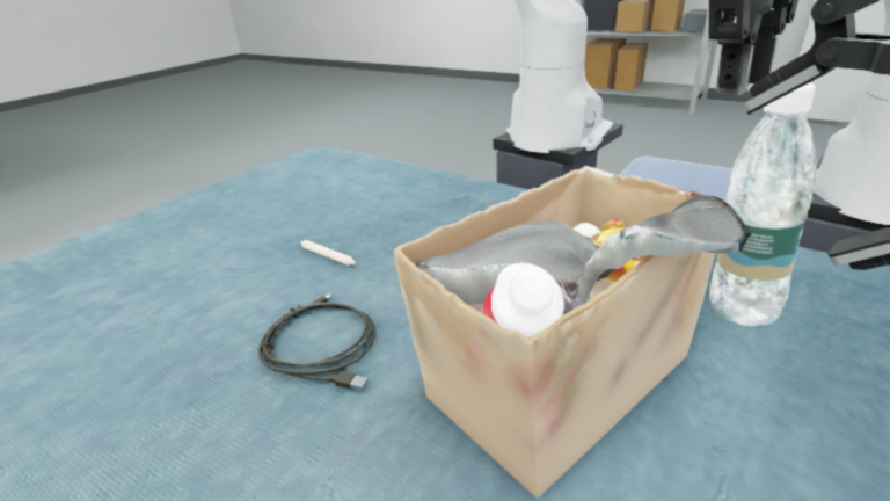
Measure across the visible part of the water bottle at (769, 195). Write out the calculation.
True size ~ 19.7 cm
Opposite edges: (743, 324), (786, 113)
Apparent size = sqrt((786 - 743)**2 + (324 - 113)**2) = 215 px
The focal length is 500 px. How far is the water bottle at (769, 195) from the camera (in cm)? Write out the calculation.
Distance from the camera = focal length * true size / apparent size = 500 * 19.7 / 215 = 45.8 cm
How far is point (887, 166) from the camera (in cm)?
60.3
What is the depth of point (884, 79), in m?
0.59
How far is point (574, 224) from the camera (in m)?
0.49
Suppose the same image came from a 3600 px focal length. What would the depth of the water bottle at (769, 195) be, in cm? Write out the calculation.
Distance from the camera = focal length * true size / apparent size = 3600 * 19.7 / 215 = 329.9 cm
